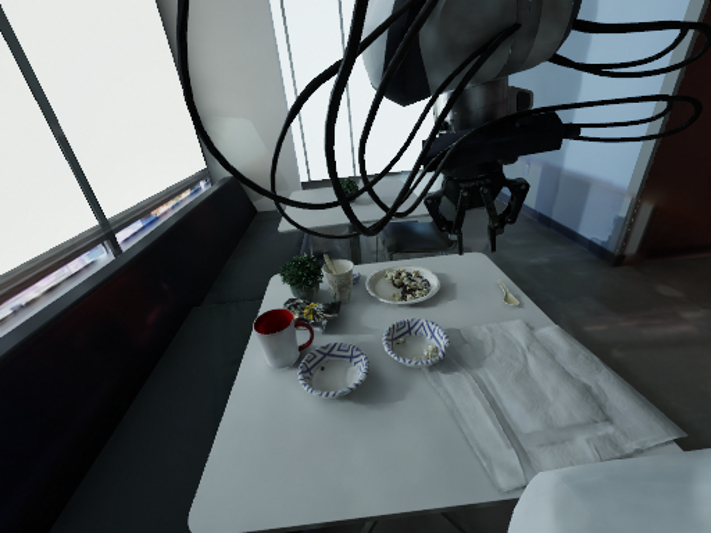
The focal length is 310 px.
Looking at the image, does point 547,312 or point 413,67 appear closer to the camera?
point 413,67

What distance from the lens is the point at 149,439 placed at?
84.4 cm

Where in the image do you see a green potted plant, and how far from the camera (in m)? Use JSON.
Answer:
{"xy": [299, 283], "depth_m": 0.897}

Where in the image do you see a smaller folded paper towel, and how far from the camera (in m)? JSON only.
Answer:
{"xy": [504, 354], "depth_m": 0.678}

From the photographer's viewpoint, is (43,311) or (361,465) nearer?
(361,465)

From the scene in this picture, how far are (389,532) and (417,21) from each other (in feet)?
4.339

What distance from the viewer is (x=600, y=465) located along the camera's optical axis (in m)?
0.118

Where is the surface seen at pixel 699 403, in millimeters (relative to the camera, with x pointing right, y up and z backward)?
(1460, -581, -1315)

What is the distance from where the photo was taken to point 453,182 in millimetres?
425

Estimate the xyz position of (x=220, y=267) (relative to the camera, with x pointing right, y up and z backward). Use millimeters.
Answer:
(-765, -4, -1748)

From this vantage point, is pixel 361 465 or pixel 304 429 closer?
pixel 361 465

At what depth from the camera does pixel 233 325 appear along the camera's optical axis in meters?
1.254

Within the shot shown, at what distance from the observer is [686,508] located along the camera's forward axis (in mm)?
86

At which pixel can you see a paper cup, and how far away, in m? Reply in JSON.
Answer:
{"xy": [343, 289], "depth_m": 0.867}

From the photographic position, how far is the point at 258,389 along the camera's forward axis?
65.8cm

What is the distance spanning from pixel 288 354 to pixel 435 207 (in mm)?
458

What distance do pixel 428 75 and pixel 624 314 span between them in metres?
2.246

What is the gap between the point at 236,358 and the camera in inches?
42.75

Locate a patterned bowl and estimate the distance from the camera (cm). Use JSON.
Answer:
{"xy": [422, 333], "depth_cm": 75.2}

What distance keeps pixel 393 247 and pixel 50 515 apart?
1604 mm

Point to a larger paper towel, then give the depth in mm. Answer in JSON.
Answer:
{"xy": [521, 462], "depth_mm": 478}

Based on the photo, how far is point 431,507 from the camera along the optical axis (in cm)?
44.4
